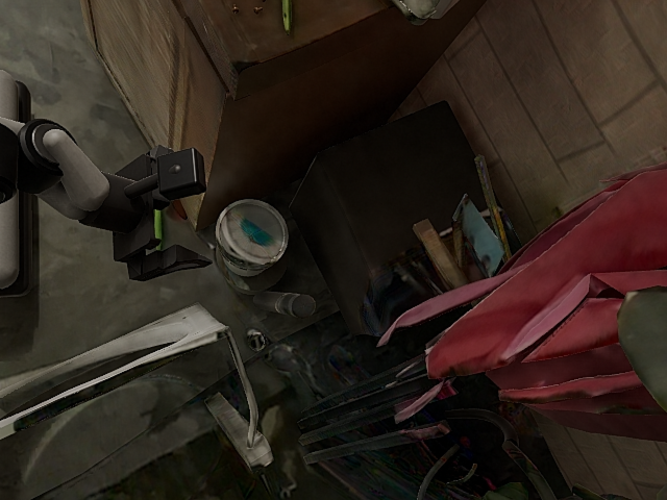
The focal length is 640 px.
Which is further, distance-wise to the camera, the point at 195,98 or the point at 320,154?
the point at 320,154

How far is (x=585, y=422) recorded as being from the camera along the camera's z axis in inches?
29.83

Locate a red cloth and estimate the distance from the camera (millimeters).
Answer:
(576,284), 739 millimeters

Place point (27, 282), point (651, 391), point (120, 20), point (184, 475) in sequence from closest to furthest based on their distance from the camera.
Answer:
point (651, 391)
point (120, 20)
point (27, 282)
point (184, 475)

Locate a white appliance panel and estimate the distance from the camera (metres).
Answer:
(247, 441), 1.149 metres

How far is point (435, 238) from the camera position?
1184 millimetres

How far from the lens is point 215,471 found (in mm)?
1517

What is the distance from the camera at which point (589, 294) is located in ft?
2.406

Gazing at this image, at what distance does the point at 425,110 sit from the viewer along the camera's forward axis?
1285 millimetres

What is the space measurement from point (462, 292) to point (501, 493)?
0.324m

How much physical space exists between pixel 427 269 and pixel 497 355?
41.6 centimetres

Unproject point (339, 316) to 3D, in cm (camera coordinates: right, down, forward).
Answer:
(1.5, 16.8, 163.4)

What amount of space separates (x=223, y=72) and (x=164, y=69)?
33.8 cm

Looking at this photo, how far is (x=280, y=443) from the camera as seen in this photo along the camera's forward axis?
1.561 m

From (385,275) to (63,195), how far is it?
67.6cm

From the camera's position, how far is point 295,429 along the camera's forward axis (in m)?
1.574

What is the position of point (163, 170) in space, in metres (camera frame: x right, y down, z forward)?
(-0.164, -0.077, 0.620)

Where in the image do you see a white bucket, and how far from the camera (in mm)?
(251, 231), 1221 mm

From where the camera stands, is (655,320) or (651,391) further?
(655,320)

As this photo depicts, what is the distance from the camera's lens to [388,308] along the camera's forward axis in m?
1.186
